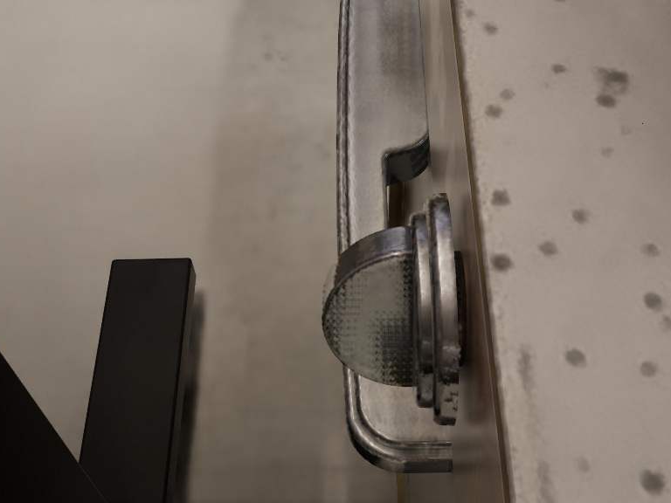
Q1. How far does the camera sit from the oven knob at (372, 312)?
(a) 0.36 m
(b) 0.59 m
(c) 0.22 m
(d) 0.13 m
A1. (c)

Q2. camera to the spot at pixel (251, 260) distance pls
(a) 0.33 m
(b) 0.85 m
(c) 0.20 m
(d) 0.53 m
A2. (b)

Q3. Could you check if the spot at pixel (180, 366) is closer to the camera than 0.3 m?
(a) No
(b) Yes
A3. (a)

Q4. the camera and the spot at pixel (217, 375) more than 1 m apart?
(a) Yes
(b) No
A4. (b)

Q5. Which would the camera see as farther away: the spot at pixel (126, 334) or the spot at pixel (241, 141)?
(a) the spot at pixel (126, 334)
(b) the spot at pixel (241, 141)
A5. (b)

Q6. What distance separates the spot at pixel (53, 148) from the camera?
(a) 0.94 m
(b) 0.21 m
(c) 0.44 m
A6. (a)

